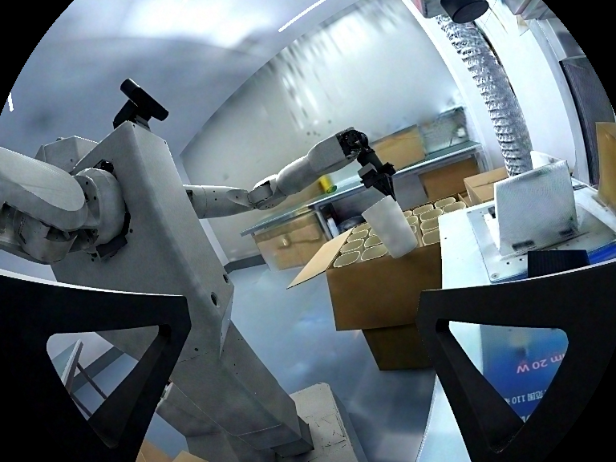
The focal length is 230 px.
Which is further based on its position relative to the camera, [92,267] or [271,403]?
[271,403]

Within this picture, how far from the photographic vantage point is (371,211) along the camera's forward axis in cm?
61.5

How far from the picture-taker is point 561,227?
0.668ft

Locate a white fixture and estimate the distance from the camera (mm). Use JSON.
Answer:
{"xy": [516, 224], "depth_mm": 257}

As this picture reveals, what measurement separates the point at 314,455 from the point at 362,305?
0.572 m

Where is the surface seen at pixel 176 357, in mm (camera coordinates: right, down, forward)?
(-47, 45, 63)

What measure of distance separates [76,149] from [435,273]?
99.6 cm

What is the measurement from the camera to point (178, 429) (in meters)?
0.435

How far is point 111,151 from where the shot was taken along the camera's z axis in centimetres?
28.7

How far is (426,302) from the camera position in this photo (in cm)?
7.0

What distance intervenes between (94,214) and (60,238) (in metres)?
0.082

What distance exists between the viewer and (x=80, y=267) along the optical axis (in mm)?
299

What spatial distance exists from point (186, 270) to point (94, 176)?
24.0cm

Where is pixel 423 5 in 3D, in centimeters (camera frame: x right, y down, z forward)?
(20.0, -39.3, 21.4)

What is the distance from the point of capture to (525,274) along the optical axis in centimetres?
21.6

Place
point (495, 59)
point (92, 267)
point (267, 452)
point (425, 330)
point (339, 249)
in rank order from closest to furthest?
point (425, 330)
point (92, 267)
point (495, 59)
point (267, 452)
point (339, 249)

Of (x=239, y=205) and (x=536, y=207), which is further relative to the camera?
(x=239, y=205)

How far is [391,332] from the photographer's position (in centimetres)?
86.2
